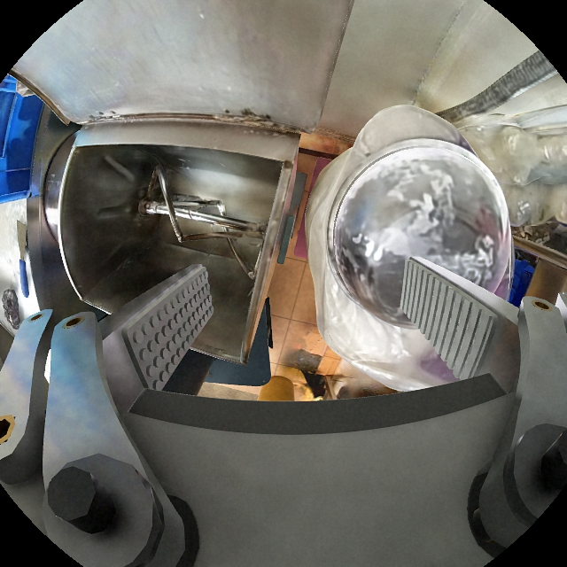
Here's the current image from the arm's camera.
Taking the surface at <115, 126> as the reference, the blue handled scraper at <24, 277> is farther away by 9.2 cm.
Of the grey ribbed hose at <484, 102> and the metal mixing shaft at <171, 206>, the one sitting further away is the metal mixing shaft.
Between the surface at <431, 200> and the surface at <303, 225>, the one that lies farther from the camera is the surface at <303, 225>.
